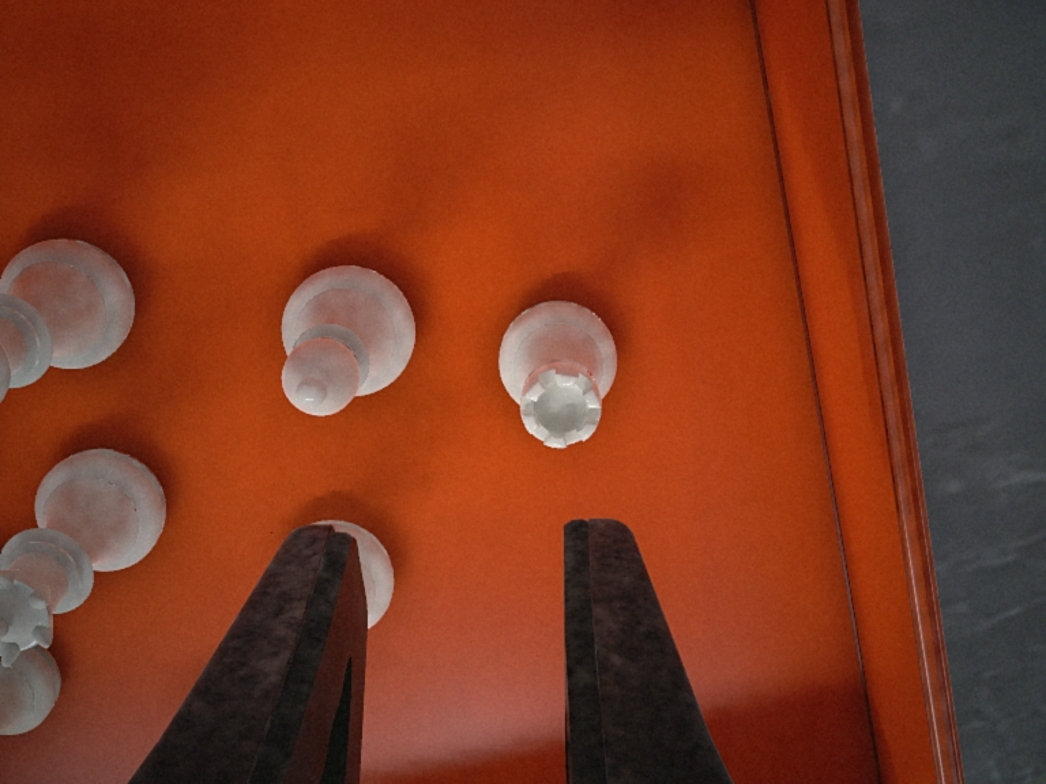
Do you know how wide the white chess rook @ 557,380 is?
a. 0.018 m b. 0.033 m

a. 0.018 m

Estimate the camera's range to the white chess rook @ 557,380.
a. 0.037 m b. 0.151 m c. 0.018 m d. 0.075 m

b. 0.151 m

